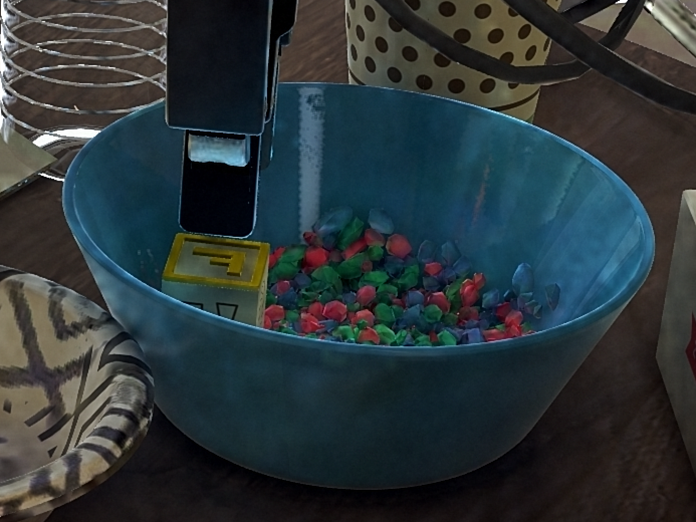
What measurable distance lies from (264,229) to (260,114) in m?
0.145

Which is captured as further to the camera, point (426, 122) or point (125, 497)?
point (426, 122)

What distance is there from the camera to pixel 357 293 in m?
0.845

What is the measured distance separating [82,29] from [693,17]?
23.4 cm

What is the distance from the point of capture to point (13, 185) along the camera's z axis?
0.911 m

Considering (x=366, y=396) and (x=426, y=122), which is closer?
(x=366, y=396)

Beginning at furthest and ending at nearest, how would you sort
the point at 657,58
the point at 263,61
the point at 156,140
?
1. the point at 657,58
2. the point at 156,140
3. the point at 263,61

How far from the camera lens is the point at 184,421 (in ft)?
2.505

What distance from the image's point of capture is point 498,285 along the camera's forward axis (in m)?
0.839

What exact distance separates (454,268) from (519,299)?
0.029 meters

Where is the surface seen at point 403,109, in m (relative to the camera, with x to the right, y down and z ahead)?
(0.018, -0.049, 0.854)

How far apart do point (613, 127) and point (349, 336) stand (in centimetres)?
22.4

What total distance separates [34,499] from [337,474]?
10.9cm

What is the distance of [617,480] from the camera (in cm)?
78.3

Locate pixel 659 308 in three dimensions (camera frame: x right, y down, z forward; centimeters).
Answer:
(10.5, 1.6, 88.1)

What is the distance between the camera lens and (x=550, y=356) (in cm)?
73.0

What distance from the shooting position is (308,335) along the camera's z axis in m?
0.825

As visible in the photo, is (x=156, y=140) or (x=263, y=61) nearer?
(x=263, y=61)

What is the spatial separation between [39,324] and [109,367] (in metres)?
0.040

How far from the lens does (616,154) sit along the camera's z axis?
988 millimetres

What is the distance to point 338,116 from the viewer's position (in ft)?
2.804

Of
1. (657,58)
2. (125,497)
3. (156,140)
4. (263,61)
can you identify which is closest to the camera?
(263,61)

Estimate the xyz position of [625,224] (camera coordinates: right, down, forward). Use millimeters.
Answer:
(84, -11, 797)
